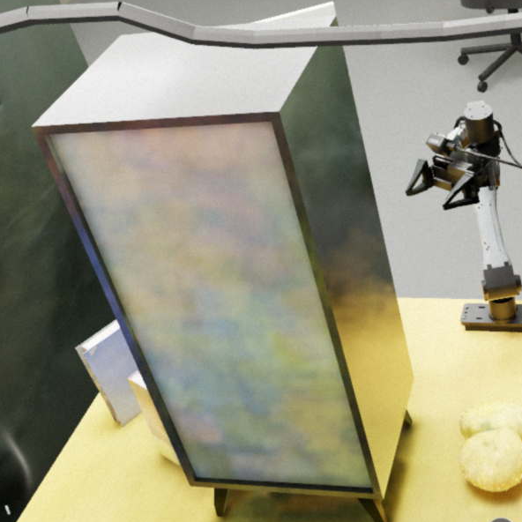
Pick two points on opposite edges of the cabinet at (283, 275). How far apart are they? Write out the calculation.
Actual size ≈ 50.0 cm
Edge pixels: (113, 312), (387, 254)
Size in pixels = √((387 − 113)² + (312 − 254)²) = 280 px
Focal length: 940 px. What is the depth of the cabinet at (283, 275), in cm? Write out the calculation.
Depth = focal length × actual size / size in pixels = 940 × 50.0 / 280 = 167.9 cm
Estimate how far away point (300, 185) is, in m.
1.347
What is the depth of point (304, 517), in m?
1.886
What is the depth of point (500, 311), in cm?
218.0
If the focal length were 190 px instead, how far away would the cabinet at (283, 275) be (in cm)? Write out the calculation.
Depth = focal length × actual size / size in pixels = 190 × 50.0 / 280 = 33.9 cm
